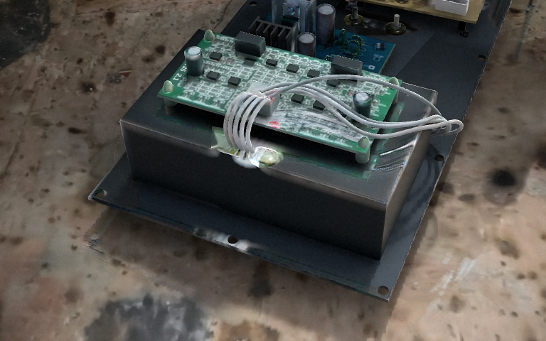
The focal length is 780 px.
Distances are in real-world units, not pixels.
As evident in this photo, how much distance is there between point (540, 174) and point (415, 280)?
9.9cm

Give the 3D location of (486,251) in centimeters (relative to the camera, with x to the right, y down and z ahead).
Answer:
(10.3, 3.9, 37.4)

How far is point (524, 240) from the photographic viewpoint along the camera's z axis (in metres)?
0.38

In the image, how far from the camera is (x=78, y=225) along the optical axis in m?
0.39

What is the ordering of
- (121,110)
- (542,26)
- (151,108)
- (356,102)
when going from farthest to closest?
1. (542,26)
2. (121,110)
3. (151,108)
4. (356,102)

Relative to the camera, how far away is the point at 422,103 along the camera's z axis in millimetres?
357

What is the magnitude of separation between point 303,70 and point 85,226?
0.13 m

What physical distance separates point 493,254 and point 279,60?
138 mm

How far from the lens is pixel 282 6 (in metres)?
0.44

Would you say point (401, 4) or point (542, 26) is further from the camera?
point (542, 26)

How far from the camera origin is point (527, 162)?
0.41 m

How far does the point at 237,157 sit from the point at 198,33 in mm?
92

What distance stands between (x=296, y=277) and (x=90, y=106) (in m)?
0.17

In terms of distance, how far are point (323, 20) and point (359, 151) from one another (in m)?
0.13

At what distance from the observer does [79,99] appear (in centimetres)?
45.2

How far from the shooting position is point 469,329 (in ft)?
1.13

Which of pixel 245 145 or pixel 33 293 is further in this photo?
pixel 33 293

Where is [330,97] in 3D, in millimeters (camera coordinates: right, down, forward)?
(25, -31, 333)

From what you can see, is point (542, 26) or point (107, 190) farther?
point (542, 26)

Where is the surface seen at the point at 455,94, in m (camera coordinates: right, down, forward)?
(0.098, -0.041, 0.417)

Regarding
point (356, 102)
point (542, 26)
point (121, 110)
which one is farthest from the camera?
point (542, 26)

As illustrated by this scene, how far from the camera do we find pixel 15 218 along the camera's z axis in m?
0.39

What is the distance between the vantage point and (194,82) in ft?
1.17
